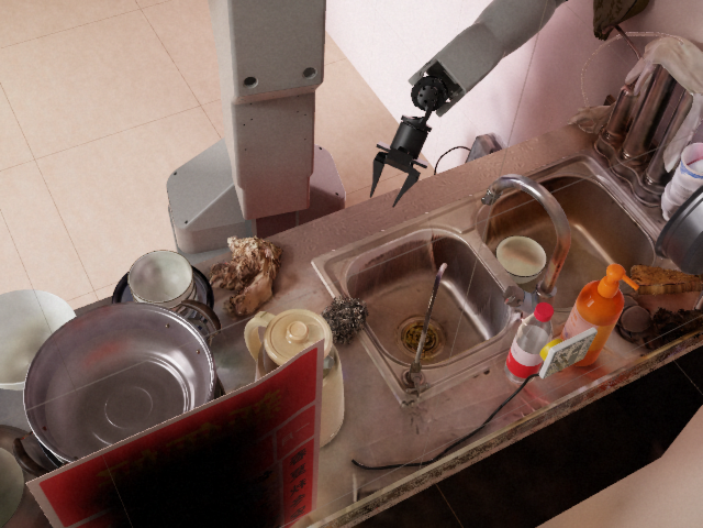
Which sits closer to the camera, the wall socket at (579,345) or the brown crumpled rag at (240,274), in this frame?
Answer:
The wall socket
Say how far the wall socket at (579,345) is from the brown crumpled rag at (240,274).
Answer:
0.69 m
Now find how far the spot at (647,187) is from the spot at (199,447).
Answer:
1.28 m
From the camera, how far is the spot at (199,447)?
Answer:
1.02 m
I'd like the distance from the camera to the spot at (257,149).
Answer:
1.99 m
